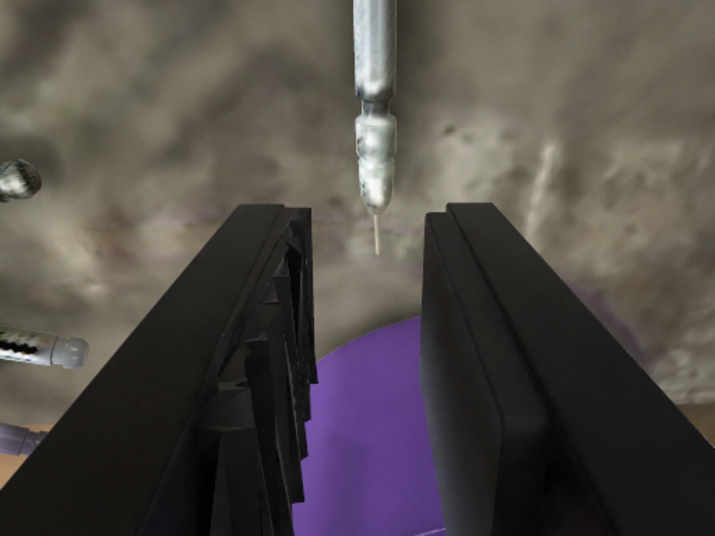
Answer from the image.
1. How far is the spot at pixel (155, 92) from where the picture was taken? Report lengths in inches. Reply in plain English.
The distance from the camera to the spot at pixel (155, 92) is 4.3 in.
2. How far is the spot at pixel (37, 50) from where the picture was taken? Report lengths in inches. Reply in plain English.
The distance from the camera to the spot at pixel (37, 50) is 4.0 in.
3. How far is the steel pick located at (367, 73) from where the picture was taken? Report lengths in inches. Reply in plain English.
The distance from the camera to the steel pick located at (367, 73) is 3.9 in.
